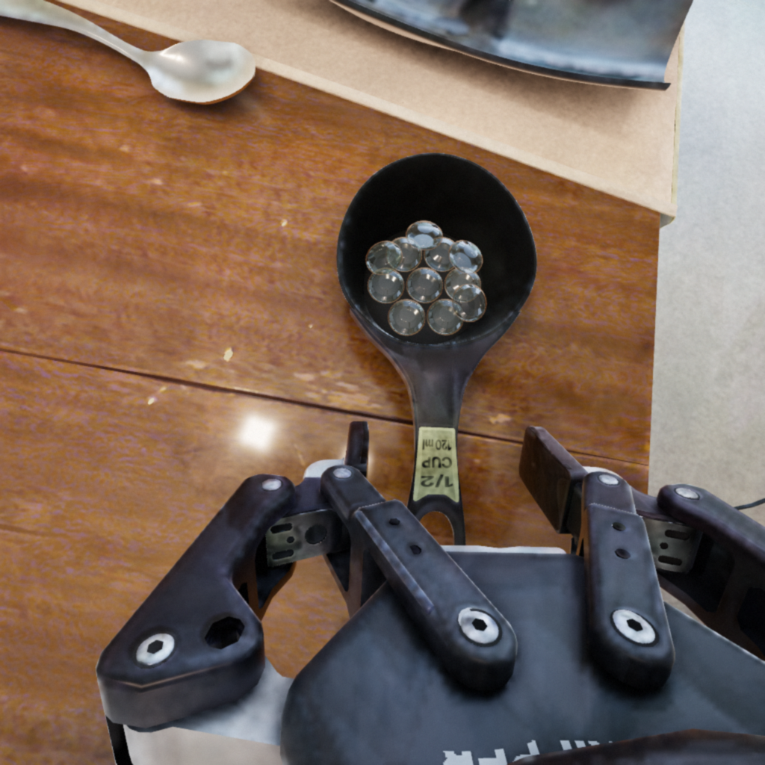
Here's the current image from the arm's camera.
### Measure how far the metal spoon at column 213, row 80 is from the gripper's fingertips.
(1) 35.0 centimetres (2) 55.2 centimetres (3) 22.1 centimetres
3

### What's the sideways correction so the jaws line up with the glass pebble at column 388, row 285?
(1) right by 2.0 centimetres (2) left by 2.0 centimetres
2

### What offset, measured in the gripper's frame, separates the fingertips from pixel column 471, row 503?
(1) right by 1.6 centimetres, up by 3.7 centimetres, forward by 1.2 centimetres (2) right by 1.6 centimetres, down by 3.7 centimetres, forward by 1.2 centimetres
2

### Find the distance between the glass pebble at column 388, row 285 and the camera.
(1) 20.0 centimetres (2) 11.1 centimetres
1

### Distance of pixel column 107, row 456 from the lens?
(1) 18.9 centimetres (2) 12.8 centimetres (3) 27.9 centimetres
1

